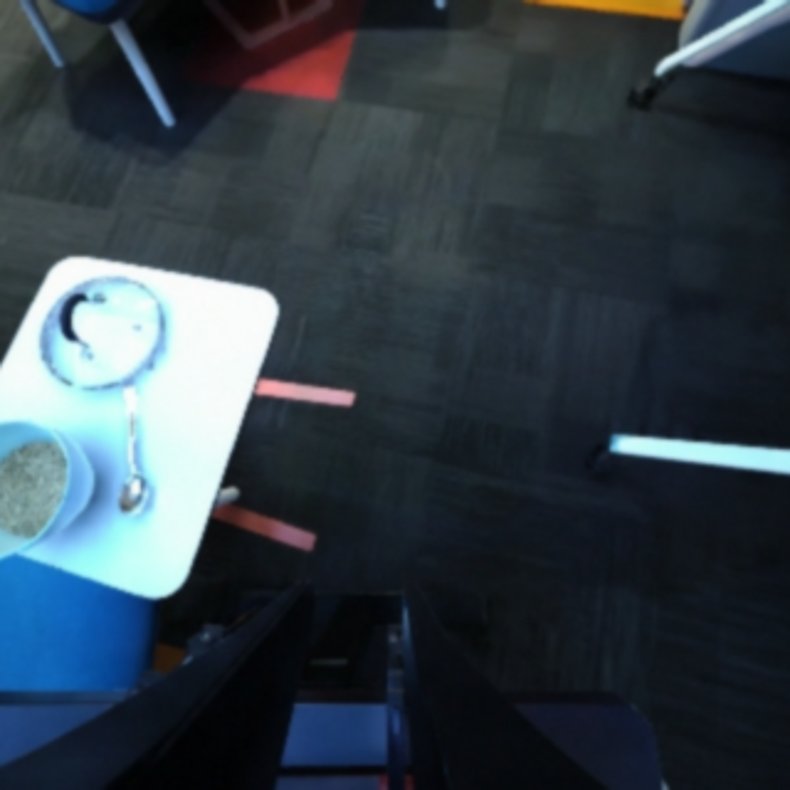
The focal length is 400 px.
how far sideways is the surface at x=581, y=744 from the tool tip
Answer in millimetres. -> Right: 156 millimetres.
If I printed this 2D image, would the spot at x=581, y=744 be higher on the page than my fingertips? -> No.
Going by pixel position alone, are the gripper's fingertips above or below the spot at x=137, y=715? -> Above.
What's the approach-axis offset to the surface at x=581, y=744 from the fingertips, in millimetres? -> 52 millimetres.
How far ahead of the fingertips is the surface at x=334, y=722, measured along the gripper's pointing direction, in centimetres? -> 6.4 centimetres.
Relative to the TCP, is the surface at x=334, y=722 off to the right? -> No.
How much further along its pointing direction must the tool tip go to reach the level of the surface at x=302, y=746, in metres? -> 0.052 metres.
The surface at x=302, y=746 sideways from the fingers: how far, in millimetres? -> Left: 65 millimetres.
